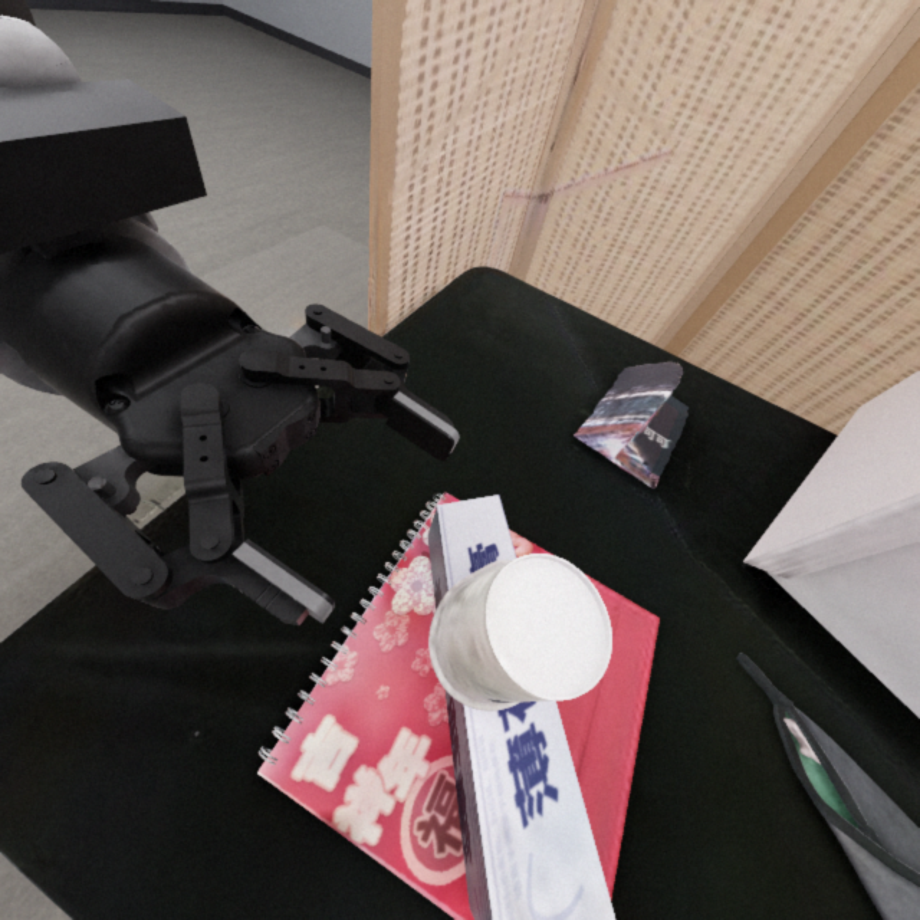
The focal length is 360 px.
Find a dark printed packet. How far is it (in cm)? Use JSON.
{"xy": [641, 421], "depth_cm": 32.9}
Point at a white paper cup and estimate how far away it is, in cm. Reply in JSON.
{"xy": [482, 667], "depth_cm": 14.7}
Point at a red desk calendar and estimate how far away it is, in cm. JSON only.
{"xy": [373, 762], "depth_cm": 20.8}
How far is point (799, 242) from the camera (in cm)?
72.5
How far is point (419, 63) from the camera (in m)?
0.40
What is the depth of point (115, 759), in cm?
19.5
